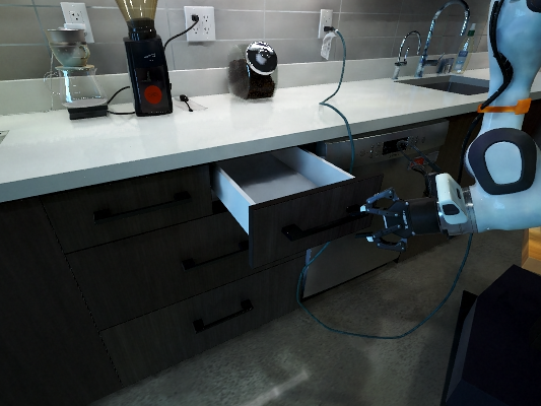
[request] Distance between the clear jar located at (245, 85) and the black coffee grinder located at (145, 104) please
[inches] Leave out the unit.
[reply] 15.2
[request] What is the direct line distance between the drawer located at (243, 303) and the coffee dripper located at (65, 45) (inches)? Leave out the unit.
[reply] 39.7
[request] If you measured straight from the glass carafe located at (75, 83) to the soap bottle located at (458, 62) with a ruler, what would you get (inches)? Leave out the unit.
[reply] 81.8
